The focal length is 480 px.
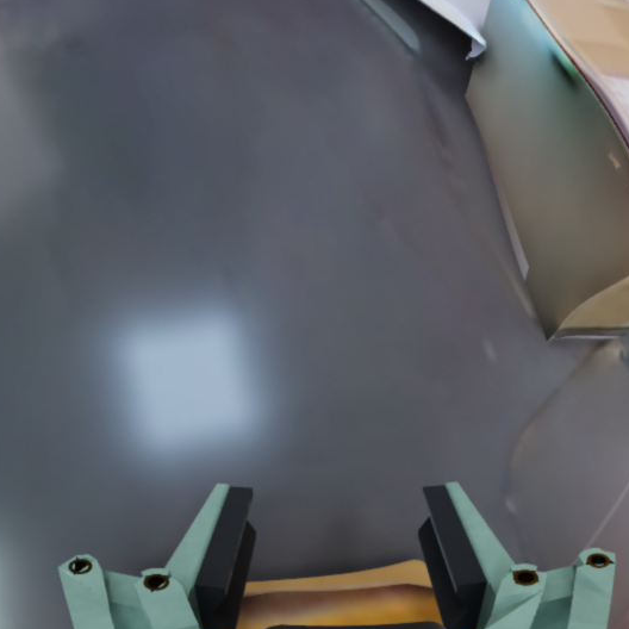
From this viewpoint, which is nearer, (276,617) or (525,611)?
(525,611)

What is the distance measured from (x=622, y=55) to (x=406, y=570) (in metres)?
0.337

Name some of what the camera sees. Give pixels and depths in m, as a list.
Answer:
- small cardboard box [601,116]: 0.224 m

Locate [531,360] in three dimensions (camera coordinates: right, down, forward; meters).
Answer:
(0.146, 0.035, 0.303)

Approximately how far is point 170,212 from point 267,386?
0.370 ft

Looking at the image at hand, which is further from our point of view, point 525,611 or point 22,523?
point 22,523

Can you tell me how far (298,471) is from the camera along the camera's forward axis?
244 mm

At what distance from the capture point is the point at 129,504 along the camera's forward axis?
216 mm

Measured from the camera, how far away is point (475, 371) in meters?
0.289

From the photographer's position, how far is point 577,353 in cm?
31.6

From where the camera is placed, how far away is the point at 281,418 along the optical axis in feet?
0.820

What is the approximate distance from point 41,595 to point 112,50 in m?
0.343

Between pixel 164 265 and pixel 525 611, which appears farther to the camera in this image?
pixel 164 265

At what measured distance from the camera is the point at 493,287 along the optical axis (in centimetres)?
31.1

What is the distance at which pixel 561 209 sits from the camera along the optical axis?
0.272 m

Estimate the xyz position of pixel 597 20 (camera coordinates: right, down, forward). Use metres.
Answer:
(0.201, -0.196, 0.248)

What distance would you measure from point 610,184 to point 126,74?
31.9 cm

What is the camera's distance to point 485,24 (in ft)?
1.025
